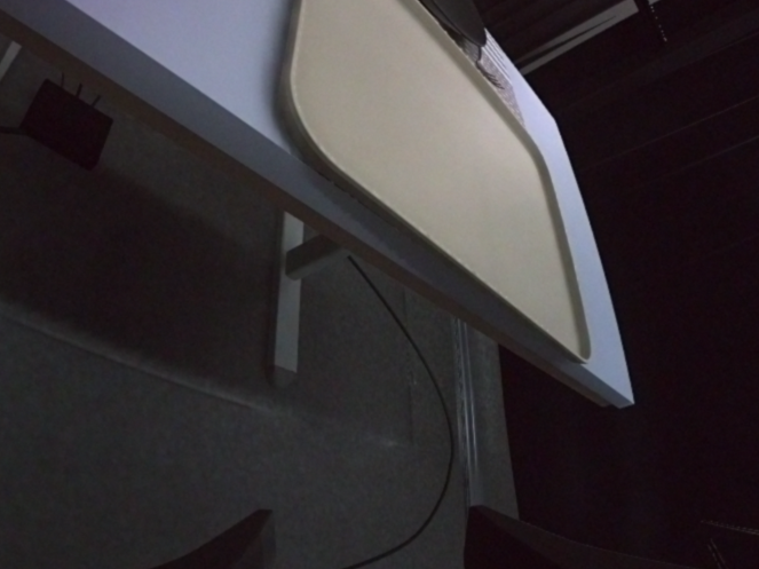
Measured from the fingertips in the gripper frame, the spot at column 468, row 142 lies 3.9 inches right, 4.1 inches up and 13.4 inches forward.
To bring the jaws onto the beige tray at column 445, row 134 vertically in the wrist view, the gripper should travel 4.2 inches up.
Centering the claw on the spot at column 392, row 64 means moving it 1.2 inches right and 6.0 inches up.
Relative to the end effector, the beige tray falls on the right.
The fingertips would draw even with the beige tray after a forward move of 12.0 inches.
